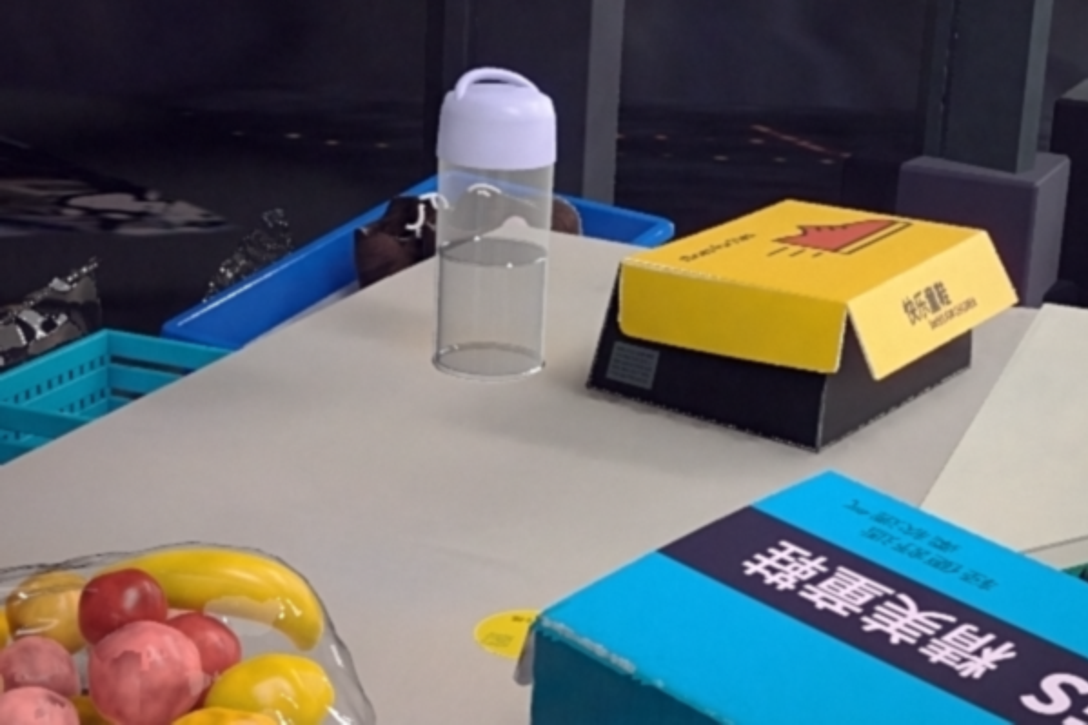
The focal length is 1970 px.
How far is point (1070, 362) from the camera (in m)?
1.184
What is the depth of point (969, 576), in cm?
59.7
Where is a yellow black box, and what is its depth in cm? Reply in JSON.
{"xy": [772, 304], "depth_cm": 99.3}
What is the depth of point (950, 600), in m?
0.581
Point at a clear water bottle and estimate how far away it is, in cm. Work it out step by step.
Position in the image: (471, 342)
Edges: (485, 382), (495, 169)
Size in the image = √((495 - 485)² + (382 - 169)²) = 213 px
Actual size ≈ 11.8 cm
Distance from the camera = focal length · actual size / size in the image = 1970 · 11.8 / 213 = 109.1 cm
